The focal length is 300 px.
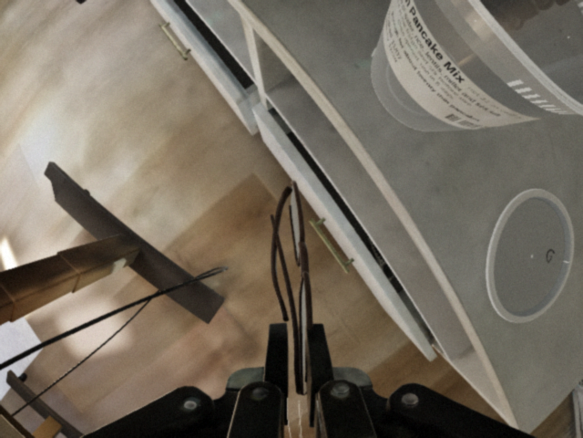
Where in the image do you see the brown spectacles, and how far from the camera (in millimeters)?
(298, 234), 166 millimeters

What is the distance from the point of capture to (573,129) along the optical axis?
0.199 m

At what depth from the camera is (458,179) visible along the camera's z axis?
0.199 m

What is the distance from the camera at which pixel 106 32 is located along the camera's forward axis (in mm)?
754

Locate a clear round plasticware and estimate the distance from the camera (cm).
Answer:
(544,266), 20.6 cm

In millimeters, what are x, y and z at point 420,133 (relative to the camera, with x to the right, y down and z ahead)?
(92, -61, 196)

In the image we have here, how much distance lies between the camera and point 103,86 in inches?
30.27

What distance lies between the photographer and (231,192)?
2.635ft

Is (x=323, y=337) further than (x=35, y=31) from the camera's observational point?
No

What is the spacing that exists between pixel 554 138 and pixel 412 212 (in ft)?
0.570

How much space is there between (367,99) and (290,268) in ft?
2.186

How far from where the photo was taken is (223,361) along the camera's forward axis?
837mm

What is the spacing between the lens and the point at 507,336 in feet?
0.690

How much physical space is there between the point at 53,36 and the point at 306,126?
44.74 inches

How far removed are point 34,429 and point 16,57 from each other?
5.665ft

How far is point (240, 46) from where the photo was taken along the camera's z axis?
15.14 inches

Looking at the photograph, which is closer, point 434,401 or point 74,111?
point 434,401

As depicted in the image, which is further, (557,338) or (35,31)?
(35,31)

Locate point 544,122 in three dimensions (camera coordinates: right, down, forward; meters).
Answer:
(0.229, -0.087, 0.198)
